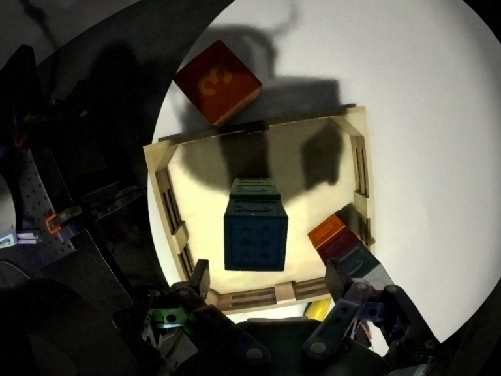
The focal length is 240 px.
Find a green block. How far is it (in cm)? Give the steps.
Pixel: (269, 192)
Opposite edges: (230, 191), (279, 192)
Size in the image = sqrt((279 - 230)^2 + (192 - 191)^2) = 49 px
Actual size: about 5.3 cm
Distance from the camera = focal length * actual size / size in the image = 240 * 5.3 / 49 = 26.0 cm
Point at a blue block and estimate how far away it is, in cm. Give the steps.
Pixel: (242, 230)
Opposite edges: (223, 235), (286, 236)
Size in the image = sqrt((286 - 223)^2 + (236 - 235)^2) = 63 px
Actual size: about 5.4 cm
Distance from the camera = focal length * actual size / size in the image = 240 * 5.4 / 63 = 20.6 cm
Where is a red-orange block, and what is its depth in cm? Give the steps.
Pixel: (321, 231)
Opposite edges: (311, 242), (339, 219)
Size in the image = sqrt((339 - 311)^2 + (242 - 219)^2) = 36 px
Actual size: about 5.3 cm
Distance from the camera = focal length * actual size / size in the image = 240 * 5.3 / 36 = 35.3 cm
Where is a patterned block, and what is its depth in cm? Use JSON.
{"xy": [208, 81], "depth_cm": 24.9}
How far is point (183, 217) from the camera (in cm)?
36.5
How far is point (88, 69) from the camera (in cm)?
97.1
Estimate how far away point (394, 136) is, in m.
0.34
